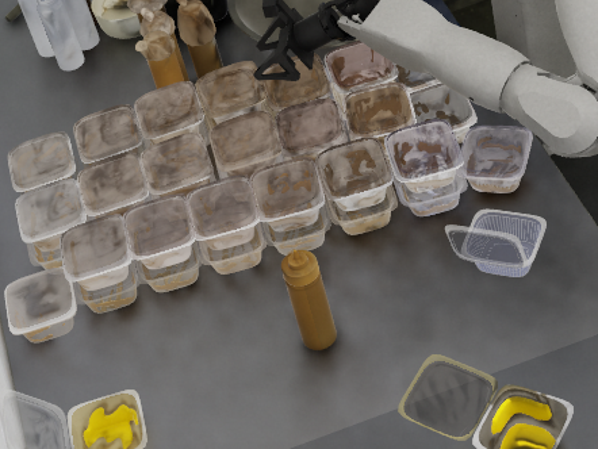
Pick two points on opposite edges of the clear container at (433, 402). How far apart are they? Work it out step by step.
True size ≈ 23.3 cm
Edge pixels: (411, 384), (561, 439)
Size in the image = √((561 − 411)² + (439 − 384)²) = 160 px
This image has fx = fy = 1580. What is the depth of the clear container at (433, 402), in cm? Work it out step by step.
Distance = focal length × true size ÷ size in the image = 1580 × 23.3 ÷ 160 = 230.1 cm
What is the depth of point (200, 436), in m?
2.47
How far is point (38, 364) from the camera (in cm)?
265.5
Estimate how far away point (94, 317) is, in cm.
270.8
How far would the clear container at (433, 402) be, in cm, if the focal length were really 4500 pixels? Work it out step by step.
Distance = focal length × true size ÷ size in the image = 4500 × 23.3 ÷ 160 = 655.3 cm
